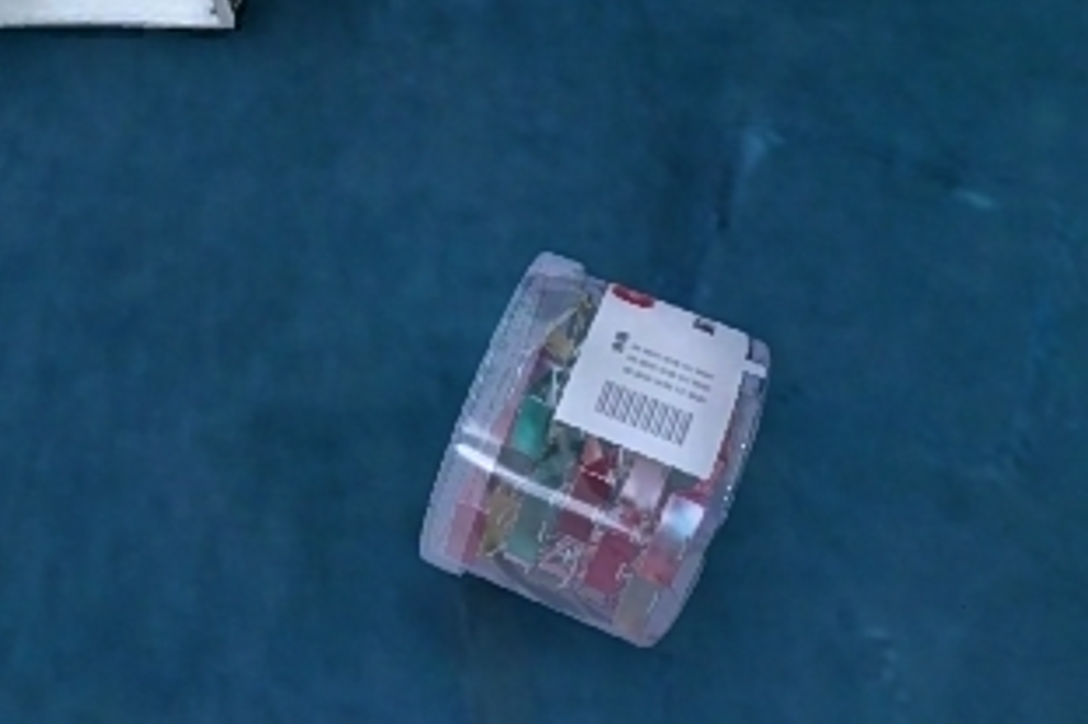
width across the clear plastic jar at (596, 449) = 2.3 inches
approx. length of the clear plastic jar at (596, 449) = 3.5 inches
